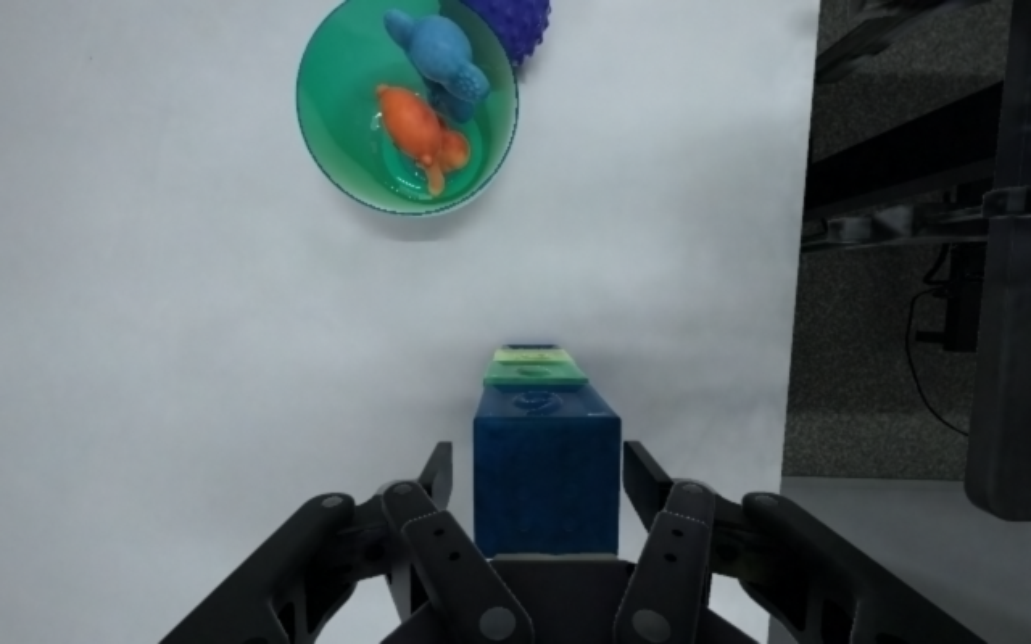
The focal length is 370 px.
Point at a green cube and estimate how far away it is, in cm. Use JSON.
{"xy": [517, 372], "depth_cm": 21.0}
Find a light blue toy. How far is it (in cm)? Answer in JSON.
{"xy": [442, 60], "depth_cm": 23.8}
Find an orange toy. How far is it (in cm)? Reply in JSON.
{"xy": [411, 127], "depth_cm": 25.6}
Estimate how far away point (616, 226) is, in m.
0.34
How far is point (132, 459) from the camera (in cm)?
35.2
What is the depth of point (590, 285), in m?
0.34
